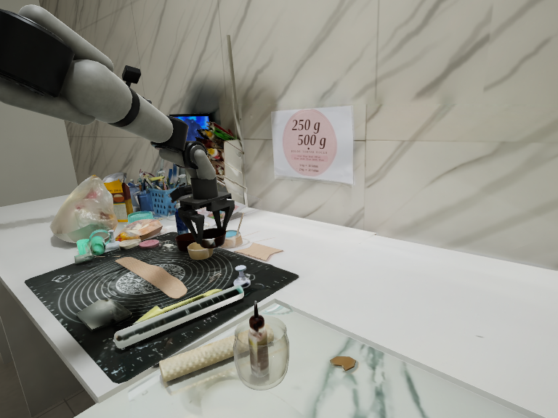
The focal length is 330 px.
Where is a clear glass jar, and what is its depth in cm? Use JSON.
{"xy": [257, 376], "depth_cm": 42.8}
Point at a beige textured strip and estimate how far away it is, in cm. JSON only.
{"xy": [172, 289], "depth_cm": 68.8}
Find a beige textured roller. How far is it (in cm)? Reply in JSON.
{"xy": [182, 365], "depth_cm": 46.4}
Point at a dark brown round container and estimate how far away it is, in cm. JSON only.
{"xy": [211, 236], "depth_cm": 80.1}
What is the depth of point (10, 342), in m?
1.20
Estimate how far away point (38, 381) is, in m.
1.29
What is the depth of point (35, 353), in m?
1.27
